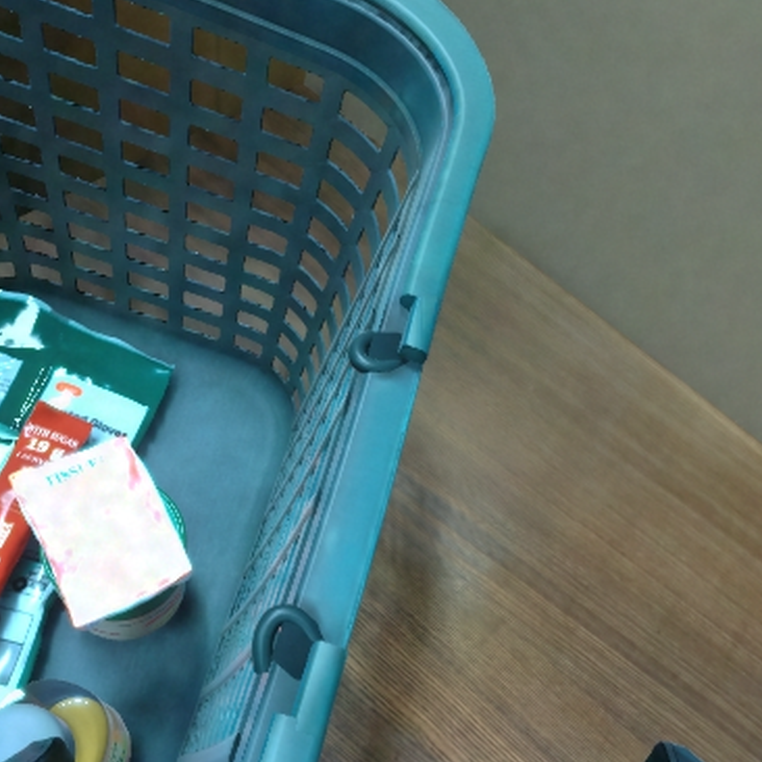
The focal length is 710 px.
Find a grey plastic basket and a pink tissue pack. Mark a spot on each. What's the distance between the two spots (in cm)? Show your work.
Grey plastic basket: at (213, 432), depth ~ 46.5 cm
Pink tissue pack: at (82, 521), depth ~ 31.1 cm
Gap across the image ~ 5.7 cm
Depth gap = 46.5 - 31.1 = 15.4 cm
Straight-line distance = sqrt(gap across the image**2 + depth gap**2) = sqrt(5.7**2 + 15.4**2) = 16.4 cm
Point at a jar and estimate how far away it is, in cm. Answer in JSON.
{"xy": [159, 613], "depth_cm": 37.0}
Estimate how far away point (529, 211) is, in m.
0.59
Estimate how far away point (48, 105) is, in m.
0.35
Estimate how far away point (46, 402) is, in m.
0.41
